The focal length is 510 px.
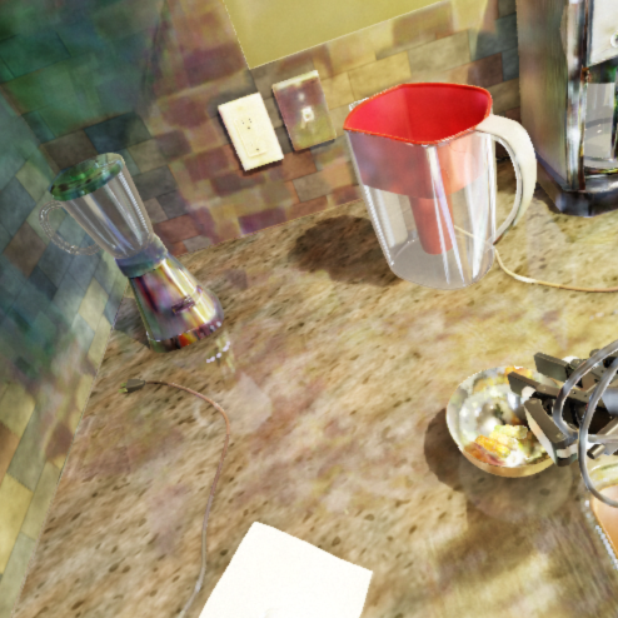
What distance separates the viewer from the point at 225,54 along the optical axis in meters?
0.830

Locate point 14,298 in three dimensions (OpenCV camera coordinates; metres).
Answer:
(-0.409, -0.013, 0.734)

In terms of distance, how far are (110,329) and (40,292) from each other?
17.0 centimetres

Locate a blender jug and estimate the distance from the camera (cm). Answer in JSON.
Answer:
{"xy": [104, 194], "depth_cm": 69.5}

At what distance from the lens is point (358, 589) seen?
47.2 cm

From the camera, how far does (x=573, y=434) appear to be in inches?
10.17

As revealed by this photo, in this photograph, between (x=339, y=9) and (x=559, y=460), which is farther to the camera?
(x=339, y=9)

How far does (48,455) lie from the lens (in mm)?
703

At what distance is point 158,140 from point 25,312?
0.369 meters

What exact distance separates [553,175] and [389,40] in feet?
1.114

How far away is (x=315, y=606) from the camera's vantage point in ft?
1.560

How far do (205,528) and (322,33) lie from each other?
741 millimetres

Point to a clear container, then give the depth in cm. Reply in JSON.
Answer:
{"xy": [410, 184], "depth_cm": 61.9}

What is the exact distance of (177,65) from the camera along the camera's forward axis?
83.8cm

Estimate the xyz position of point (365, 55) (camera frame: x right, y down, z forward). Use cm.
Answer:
(9.4, -41.1, 83.8)

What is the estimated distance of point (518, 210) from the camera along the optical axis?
0.600 meters

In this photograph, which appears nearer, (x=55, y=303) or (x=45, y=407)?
(x=45, y=407)

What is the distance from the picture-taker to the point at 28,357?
724mm
